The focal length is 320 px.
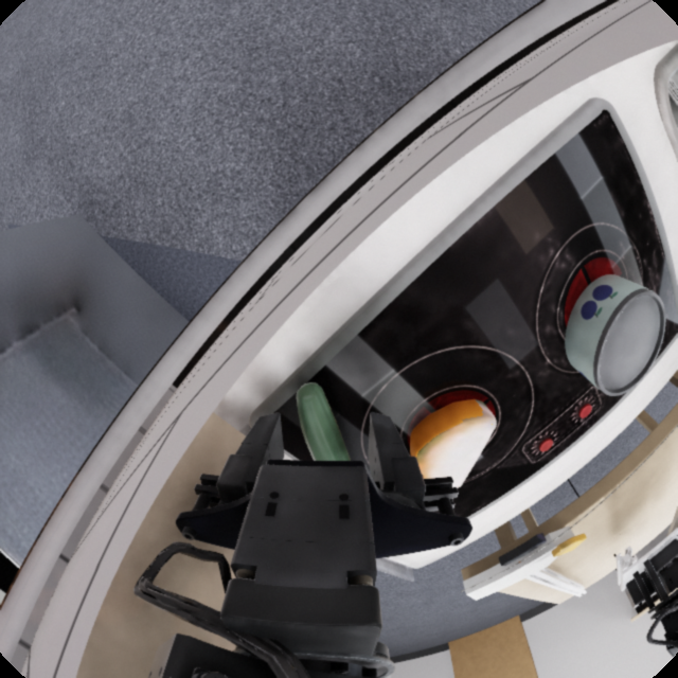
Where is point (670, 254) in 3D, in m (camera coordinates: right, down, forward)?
(0.223, -0.057, 0.125)

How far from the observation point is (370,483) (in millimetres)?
80

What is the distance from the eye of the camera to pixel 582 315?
0.13 metres

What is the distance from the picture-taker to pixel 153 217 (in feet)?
1.98

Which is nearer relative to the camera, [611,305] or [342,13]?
[611,305]

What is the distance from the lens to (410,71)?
48.6cm

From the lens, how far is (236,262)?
65.6 cm

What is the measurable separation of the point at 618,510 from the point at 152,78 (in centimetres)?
117.2

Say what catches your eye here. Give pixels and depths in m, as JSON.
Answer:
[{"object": "green cucumber", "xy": [314, 409], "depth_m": 0.143}]

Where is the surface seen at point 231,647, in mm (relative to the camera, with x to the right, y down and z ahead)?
(-41, 119, 76)

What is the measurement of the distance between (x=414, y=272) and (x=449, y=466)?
10.6cm

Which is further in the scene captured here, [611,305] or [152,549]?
[611,305]

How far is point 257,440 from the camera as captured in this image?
0.12m

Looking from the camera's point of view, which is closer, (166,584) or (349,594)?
(349,594)

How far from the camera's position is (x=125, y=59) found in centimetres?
42.6

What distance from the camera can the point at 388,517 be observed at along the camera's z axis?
3.32 inches

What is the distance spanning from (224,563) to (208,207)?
26.98 inches

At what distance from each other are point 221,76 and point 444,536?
0.79 m
